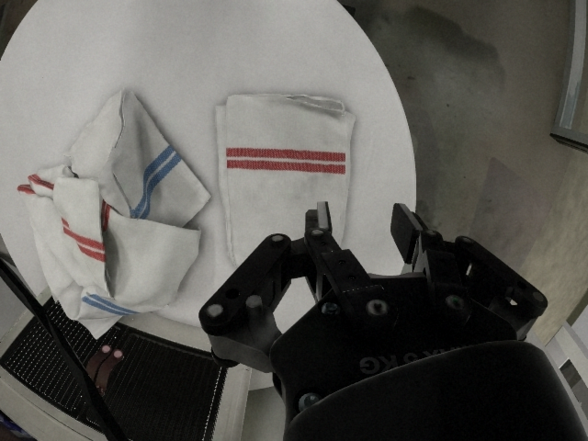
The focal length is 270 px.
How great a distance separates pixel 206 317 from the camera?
0.075 meters

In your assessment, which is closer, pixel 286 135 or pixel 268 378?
pixel 286 135

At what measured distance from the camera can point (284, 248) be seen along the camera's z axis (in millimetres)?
111

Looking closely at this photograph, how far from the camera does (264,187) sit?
317 millimetres

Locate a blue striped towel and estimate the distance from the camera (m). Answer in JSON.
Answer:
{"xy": [137, 163], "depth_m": 0.267}

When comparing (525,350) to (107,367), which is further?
(107,367)

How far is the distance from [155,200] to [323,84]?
0.811ft

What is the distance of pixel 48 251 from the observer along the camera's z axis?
30.4 cm

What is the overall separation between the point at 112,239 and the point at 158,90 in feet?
0.631

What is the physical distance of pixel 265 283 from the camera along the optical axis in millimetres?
97

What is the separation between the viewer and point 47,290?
0.367m

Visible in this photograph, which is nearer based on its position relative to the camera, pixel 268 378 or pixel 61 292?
pixel 61 292

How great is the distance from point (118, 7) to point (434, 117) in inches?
42.96

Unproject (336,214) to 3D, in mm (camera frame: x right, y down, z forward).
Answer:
(53, -7, 328)

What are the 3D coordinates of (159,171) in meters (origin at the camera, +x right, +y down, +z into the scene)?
(-0.168, -0.062, 0.301)

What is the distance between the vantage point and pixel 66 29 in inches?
8.48

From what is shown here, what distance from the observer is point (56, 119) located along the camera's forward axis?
0.906 feet

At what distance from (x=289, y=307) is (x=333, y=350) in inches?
14.01
